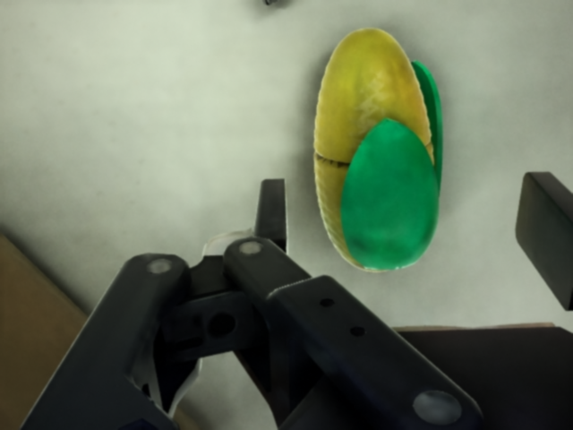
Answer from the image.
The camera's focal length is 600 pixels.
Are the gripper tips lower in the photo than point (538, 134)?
yes
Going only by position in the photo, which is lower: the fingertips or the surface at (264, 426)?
the surface at (264, 426)
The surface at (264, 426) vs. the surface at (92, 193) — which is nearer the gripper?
the surface at (92, 193)
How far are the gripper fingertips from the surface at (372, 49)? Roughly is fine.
0.04 m
